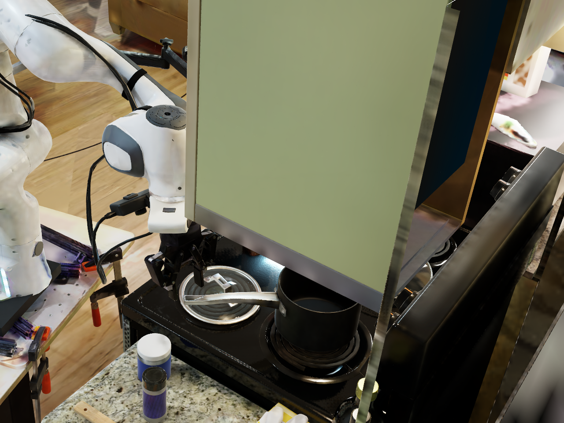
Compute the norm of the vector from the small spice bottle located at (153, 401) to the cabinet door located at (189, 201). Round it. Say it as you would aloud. Fifty-seven centimetres
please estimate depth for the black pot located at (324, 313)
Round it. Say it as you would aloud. One hundred fifty centimetres
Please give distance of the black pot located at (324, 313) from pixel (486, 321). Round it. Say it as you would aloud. Thirty-nine centimetres
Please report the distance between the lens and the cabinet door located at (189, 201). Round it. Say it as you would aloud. One hundred two centimetres
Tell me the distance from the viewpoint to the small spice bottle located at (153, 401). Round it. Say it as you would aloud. One hundred forty-four centimetres
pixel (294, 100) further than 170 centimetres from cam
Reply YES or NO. NO
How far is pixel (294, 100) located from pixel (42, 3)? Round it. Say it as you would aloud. Seventy centimetres
